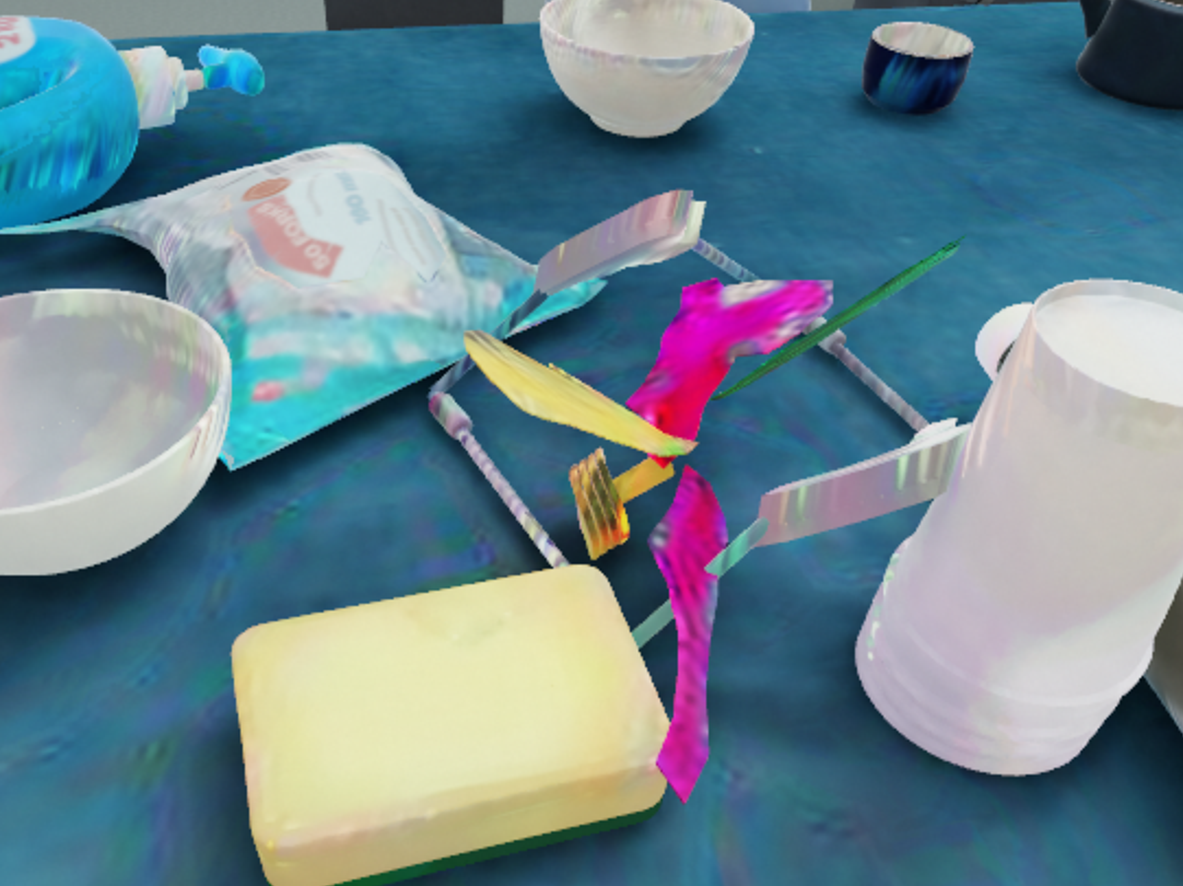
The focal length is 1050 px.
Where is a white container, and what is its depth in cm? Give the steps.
Pixel: (1035, 635)
Opposite edges: (944, 760), (1178, 293)
Span in pixels = sqrt((1178 - 944)**2 + (760 - 293)**2) = 522 px
Physical span ~ 13.9 cm
Distance = focal length * physical span / span in pixels = 1050 * 13.9 / 522 = 28.0 cm
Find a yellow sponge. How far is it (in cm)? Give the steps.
Pixel: (348, 723)
Opposite edges: (245, 771), (655, 689)
Span in pixels = sqrt((655 - 245)**2 + (771 - 689)**2) = 418 px
Physical span ~ 11.0 cm
Distance = focal length * physical span / span in pixels = 1050 * 11.0 / 418 = 27.6 cm
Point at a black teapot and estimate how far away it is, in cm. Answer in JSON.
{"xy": [1162, 68], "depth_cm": 65.7}
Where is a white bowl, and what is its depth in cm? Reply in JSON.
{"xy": [123, 383], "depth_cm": 39.1}
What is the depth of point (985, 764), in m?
0.305
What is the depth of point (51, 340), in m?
0.381
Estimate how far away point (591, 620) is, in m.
0.305
